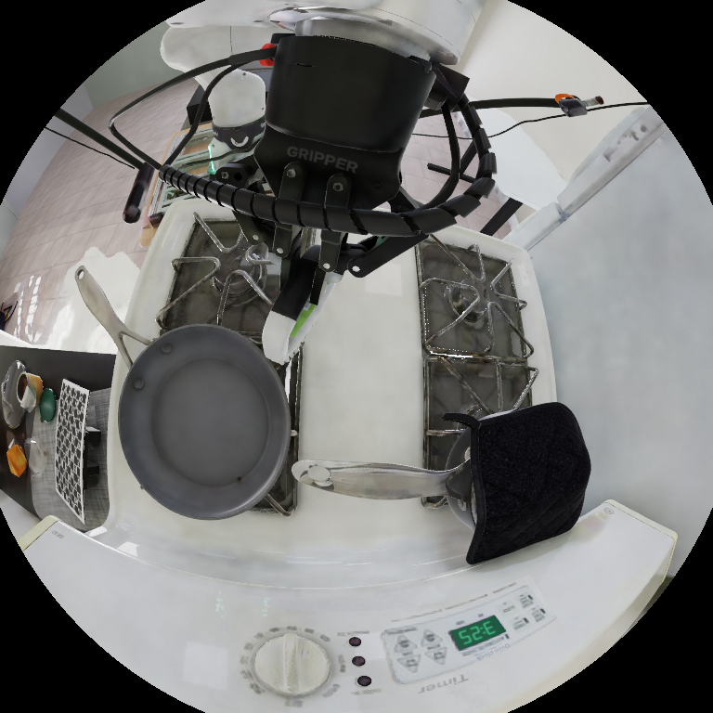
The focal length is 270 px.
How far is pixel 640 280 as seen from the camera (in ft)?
0.79

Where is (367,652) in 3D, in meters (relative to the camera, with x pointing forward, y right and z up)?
(0.101, 0.007, -0.204)

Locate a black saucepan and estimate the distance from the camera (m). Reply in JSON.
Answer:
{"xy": [353, 474], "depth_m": 0.181}

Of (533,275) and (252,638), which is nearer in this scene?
(252,638)

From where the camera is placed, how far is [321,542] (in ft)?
0.96

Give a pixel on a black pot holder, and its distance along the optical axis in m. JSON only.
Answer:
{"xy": [542, 466], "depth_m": 0.198}

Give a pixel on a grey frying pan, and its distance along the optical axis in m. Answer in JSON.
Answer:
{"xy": [177, 402], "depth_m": 0.265}

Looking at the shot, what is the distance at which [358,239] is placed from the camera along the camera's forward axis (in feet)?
1.36

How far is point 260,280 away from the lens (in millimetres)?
381

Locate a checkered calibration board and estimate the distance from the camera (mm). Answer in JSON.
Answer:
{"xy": [70, 436], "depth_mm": 322}

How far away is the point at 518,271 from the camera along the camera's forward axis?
475mm

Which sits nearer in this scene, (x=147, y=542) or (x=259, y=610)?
(x=259, y=610)

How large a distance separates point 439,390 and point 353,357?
5.67 inches

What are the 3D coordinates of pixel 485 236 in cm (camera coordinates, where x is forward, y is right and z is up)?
(46.6, 26.4, 24.7)

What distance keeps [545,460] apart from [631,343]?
0.977 ft

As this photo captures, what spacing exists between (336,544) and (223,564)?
0.503 ft

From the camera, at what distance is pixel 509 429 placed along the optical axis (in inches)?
8.81

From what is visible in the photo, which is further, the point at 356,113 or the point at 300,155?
the point at 300,155

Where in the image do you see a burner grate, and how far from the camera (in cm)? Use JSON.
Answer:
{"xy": [300, 367], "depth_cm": 33.9}

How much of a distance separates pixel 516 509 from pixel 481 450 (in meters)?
0.07

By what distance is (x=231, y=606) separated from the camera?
12.5 cm

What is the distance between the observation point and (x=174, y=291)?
1.096 ft
